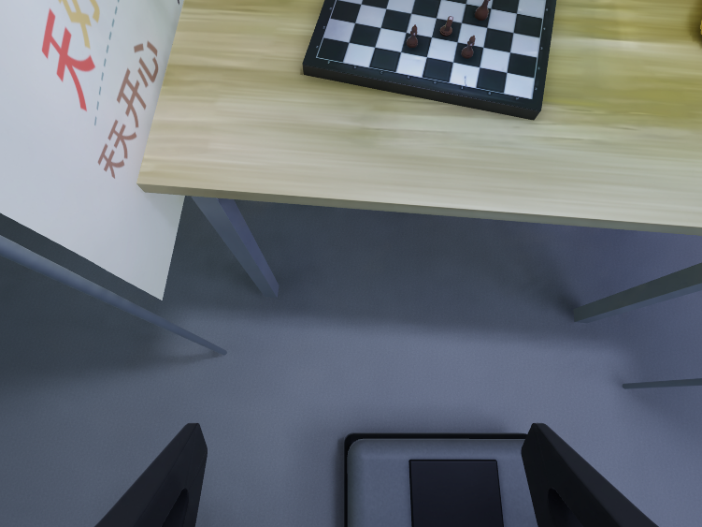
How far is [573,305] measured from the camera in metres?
1.251

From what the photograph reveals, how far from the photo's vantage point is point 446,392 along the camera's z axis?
115.7cm

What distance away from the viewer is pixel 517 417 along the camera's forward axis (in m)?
1.143

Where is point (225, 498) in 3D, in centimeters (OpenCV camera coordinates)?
(-33.3, 62.2, 105.2)

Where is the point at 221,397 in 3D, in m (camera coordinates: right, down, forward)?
(-0.370, 0.379, 1.130)

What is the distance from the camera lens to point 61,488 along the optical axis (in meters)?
1.044

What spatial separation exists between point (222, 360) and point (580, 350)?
1055mm

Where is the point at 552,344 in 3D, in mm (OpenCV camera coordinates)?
(596, 241, 1211)

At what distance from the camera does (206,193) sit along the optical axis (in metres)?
0.525

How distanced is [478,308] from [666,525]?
0.724 m

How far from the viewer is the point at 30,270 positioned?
1224 millimetres

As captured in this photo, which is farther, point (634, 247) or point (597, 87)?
point (634, 247)

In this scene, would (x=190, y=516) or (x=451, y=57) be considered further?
(x=451, y=57)

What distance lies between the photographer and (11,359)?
1.140 meters

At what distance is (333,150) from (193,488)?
482mm

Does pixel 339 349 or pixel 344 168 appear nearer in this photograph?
pixel 344 168

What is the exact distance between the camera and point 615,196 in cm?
52.9

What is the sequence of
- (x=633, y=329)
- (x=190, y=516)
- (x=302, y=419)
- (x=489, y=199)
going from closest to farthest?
(x=190, y=516) → (x=489, y=199) → (x=302, y=419) → (x=633, y=329)

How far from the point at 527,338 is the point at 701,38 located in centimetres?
81.5

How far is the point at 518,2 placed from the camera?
601mm

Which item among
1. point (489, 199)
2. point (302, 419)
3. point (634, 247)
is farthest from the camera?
point (634, 247)

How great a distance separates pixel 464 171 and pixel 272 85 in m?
0.290

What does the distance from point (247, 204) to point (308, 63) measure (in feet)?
2.685
